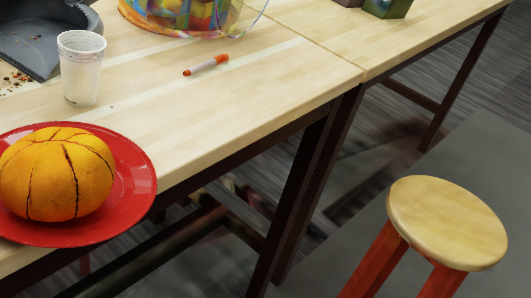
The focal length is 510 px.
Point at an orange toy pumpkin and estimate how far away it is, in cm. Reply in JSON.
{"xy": [51, 171], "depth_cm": 61.8}
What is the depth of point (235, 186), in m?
1.87
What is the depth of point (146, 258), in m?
1.50
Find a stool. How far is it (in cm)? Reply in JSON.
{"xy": [436, 227], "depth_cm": 137.3}
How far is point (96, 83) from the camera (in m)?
0.88
